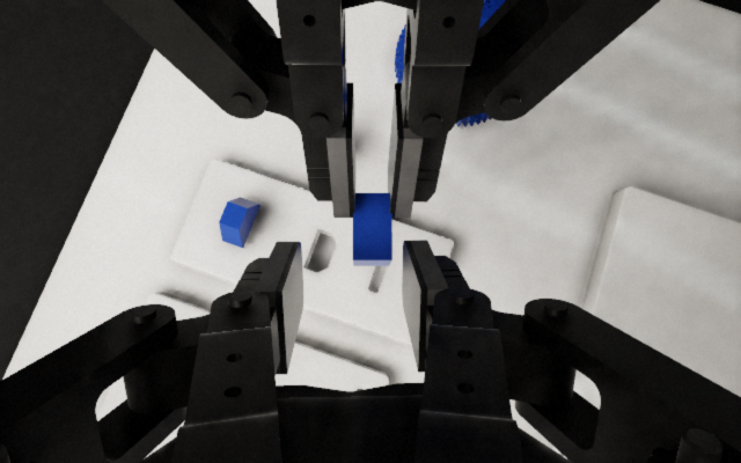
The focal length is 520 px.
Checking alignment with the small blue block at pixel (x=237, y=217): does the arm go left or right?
Left.

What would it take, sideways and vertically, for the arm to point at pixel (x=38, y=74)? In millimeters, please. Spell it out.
One hundred fifty-six millimetres to the left, then fifty-two millimetres up.

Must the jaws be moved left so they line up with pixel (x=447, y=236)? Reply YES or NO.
NO.

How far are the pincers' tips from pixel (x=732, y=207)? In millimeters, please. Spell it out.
Two hundred one millimetres.

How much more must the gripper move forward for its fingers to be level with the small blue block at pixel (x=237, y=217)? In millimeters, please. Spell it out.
Sixty-eight millimetres.

